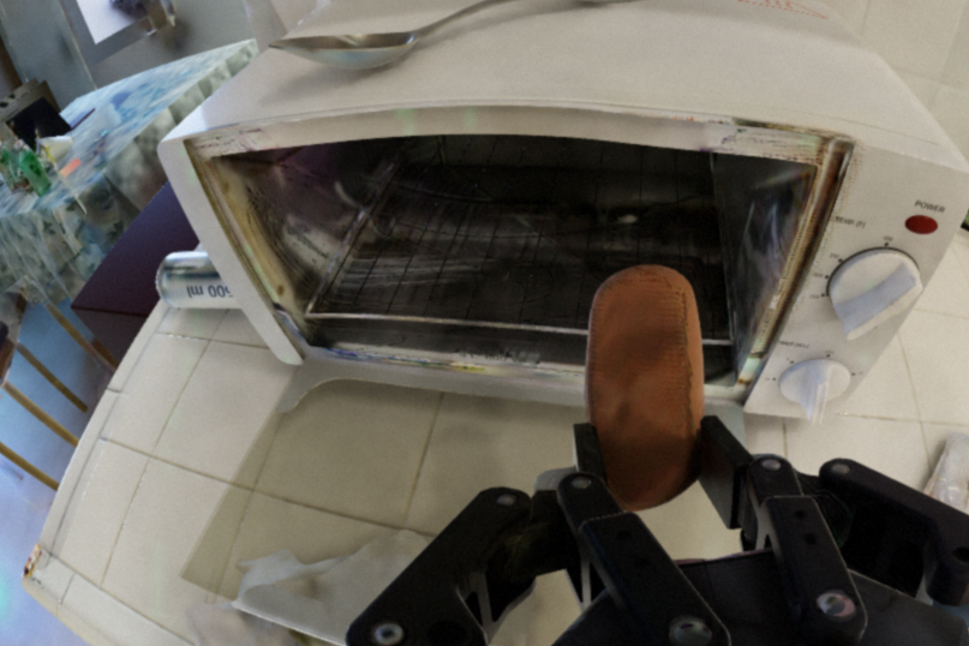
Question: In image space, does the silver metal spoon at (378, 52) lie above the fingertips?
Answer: Yes.

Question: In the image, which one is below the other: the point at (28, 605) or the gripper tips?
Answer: The point at (28, 605) appears below the gripper tips in the image.

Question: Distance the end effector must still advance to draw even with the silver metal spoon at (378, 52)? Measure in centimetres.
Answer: 5.0 cm.

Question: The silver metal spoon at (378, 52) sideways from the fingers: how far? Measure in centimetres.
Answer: 10.0 cm to the left.

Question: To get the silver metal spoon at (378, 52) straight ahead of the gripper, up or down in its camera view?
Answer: Up, toward the silver metal spoon at (378, 52).

